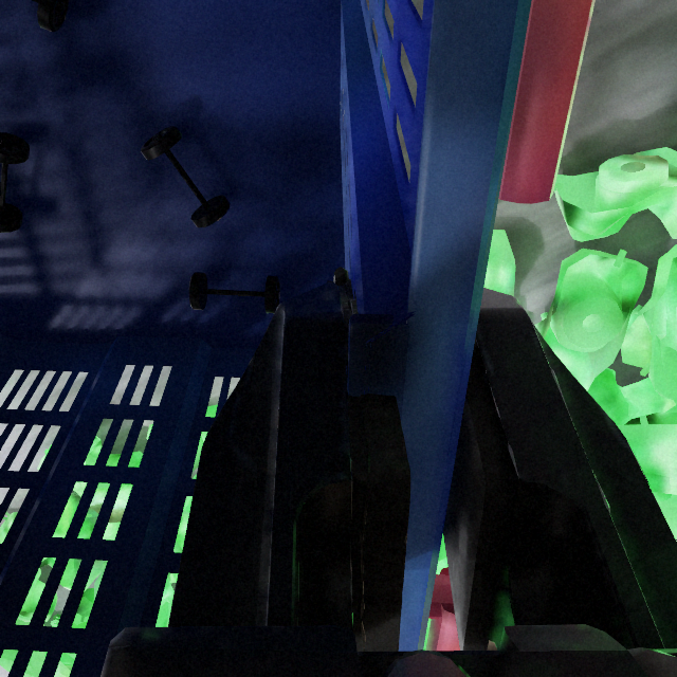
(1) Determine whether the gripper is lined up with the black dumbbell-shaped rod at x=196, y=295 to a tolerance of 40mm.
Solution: No.
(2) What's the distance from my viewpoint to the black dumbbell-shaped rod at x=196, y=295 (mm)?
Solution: The black dumbbell-shaped rod at x=196, y=295 sits about 220mm away.
